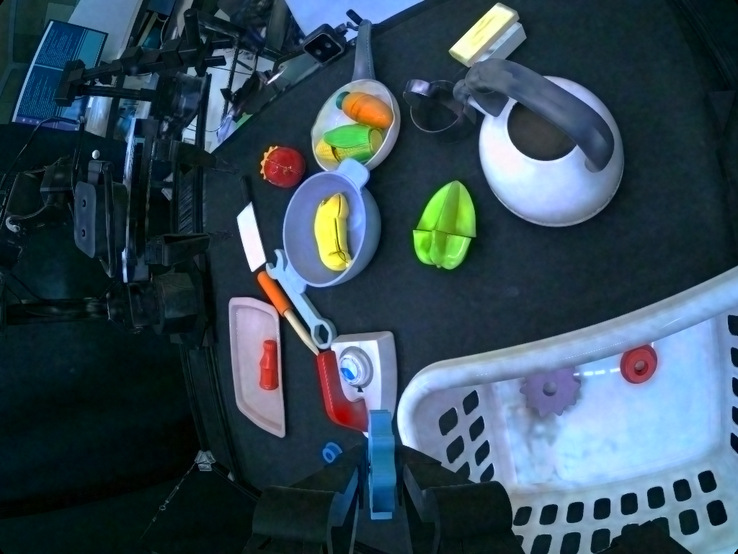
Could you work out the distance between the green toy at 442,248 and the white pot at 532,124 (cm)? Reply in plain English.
Going straight from the green toy at 442,248 to the white pot at 532,124 covers 14.2 cm.
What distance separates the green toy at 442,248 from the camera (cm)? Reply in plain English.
From the lens, the green toy at 442,248 is about 25.2 cm away.
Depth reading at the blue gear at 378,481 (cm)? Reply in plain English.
The blue gear at 378,481 has a depth from the camera of 10.2 cm.
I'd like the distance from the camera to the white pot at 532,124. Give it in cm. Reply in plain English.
From the lens, the white pot at 532,124 is about 23.1 cm away.
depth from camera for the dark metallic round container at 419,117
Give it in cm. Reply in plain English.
The estimated depth of the dark metallic round container at 419,117 from the camera is 28.2 cm.
